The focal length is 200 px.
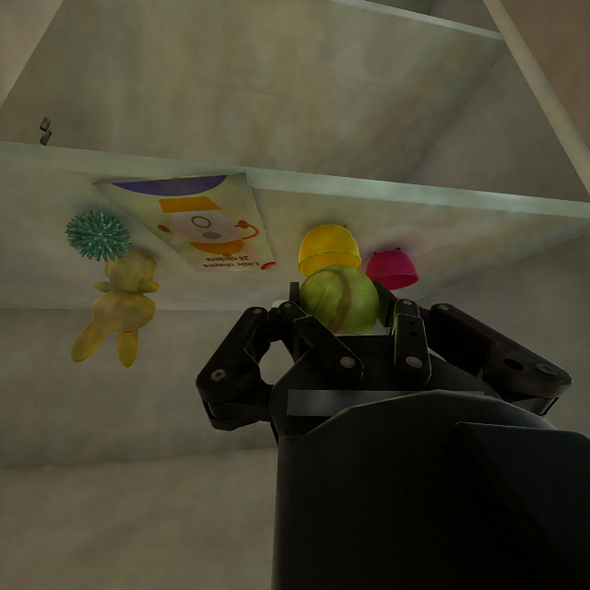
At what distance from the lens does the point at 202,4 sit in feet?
0.783

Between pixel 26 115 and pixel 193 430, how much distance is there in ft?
2.108

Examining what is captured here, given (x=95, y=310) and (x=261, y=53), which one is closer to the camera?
(x=95, y=310)

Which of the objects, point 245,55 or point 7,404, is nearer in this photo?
point 245,55

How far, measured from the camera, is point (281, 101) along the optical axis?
13.05 inches

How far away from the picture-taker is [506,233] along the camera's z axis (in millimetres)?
204

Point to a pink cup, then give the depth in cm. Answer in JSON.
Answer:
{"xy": [383, 264], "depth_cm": 21.7}

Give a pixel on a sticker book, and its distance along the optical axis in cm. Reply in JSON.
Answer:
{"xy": [202, 236], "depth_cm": 19.5}

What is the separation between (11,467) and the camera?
37.2 cm

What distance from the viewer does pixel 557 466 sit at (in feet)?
0.091

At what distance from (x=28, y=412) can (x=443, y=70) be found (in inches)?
37.11

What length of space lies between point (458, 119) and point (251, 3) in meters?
0.357

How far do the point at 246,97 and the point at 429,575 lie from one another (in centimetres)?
47.2

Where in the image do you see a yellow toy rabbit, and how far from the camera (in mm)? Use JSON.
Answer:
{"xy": [129, 309], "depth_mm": 200}

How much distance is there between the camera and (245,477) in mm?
330

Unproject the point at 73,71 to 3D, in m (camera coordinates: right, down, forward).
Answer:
(-0.319, -0.322, 0.291)

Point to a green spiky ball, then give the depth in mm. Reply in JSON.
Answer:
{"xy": [100, 230], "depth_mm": 159}

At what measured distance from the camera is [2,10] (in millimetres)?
135

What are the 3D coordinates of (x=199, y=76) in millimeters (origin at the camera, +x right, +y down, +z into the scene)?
(-142, -324, 300)

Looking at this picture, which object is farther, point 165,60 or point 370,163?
point 370,163

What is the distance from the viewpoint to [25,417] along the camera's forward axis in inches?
15.61
